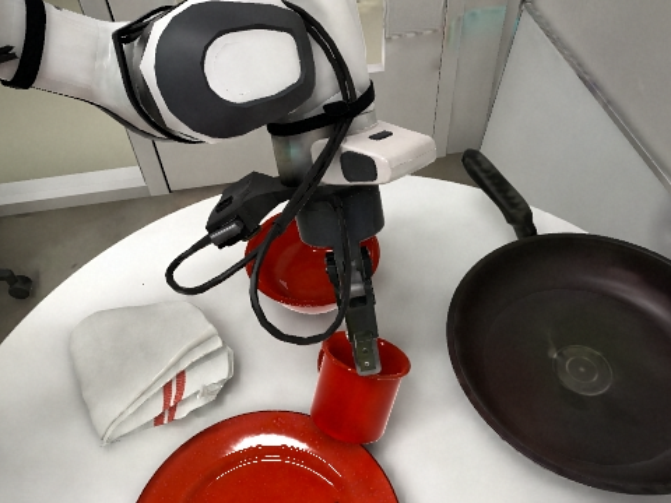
Which one is more distant from the lens: the spot at 358,443 or the spot at 63,41?
=> The spot at 358,443
Roughly how much farther back than the spot at 139,67 is the black frying pan at 631,386?
=> 255 mm
I'm trying to tell which is farther from the camera, the spot at 0,66 or the white cloth at 132,383.
=> The white cloth at 132,383
i need the depth for the spot at 583,348
=> 688 mm
Can you estimate how far the black frying pan at 631,386 is from the white cloth at 132,383?
=> 543 mm
Of the two, the spot at 380,115 and the spot at 624,31, which one is farther back?
=> The spot at 380,115
